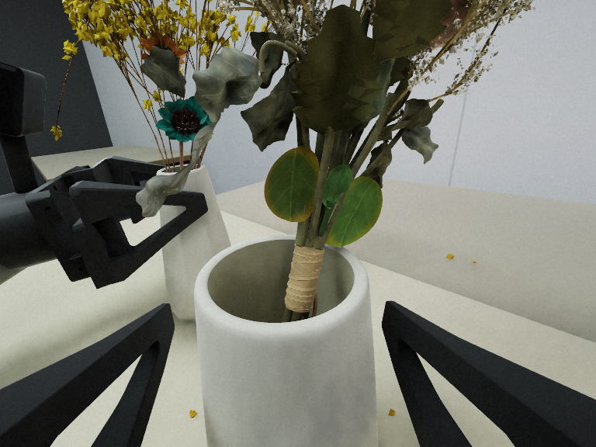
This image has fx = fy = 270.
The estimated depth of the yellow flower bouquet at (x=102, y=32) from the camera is 144 mm.
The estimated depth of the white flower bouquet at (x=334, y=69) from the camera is 65 mm.
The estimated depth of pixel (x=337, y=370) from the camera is 73 mm.
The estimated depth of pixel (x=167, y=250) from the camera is 226 mm.
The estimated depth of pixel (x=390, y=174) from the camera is 751 mm.
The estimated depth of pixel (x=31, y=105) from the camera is 164 mm.
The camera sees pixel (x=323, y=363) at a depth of 70 mm.
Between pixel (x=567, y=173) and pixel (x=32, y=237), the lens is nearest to pixel (x=32, y=237).
